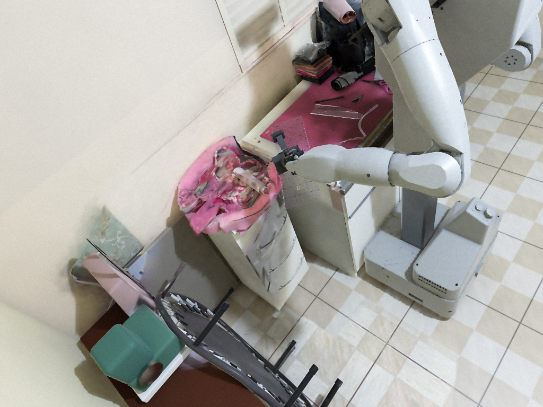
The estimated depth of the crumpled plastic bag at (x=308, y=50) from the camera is 1.82 meters.
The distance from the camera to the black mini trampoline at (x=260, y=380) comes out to 1.54 meters.
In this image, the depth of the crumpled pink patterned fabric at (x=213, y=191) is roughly 1.62 meters.
